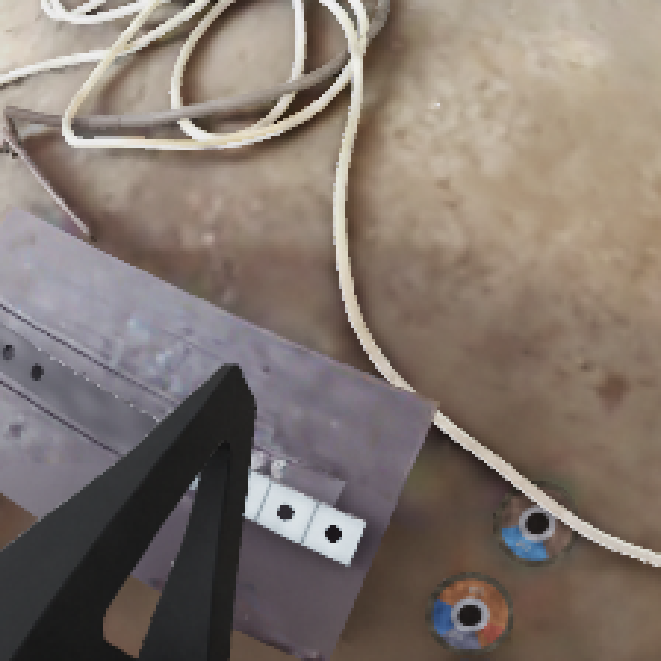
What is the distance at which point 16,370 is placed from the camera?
0.429 metres

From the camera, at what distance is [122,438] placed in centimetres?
40.7

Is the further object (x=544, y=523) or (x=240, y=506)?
(x=544, y=523)

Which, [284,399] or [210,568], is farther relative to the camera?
[284,399]

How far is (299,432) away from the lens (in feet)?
1.320

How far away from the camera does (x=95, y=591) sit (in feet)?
0.250

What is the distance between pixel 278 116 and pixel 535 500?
40.9 centimetres

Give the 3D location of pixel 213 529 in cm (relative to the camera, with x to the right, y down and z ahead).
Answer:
(-2.3, 3.7, 11.4)

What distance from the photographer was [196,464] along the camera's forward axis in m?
0.105

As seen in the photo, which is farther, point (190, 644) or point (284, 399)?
point (284, 399)

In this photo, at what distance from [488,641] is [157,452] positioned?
44.6 centimetres

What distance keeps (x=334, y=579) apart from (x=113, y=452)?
0.173 metres

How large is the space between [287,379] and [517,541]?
0.227 meters

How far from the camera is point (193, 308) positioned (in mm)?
430

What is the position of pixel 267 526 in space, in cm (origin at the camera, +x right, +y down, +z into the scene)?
(-4.4, 12.3, 38.3)

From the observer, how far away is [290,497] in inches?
15.14

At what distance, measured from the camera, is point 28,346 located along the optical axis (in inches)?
16.96
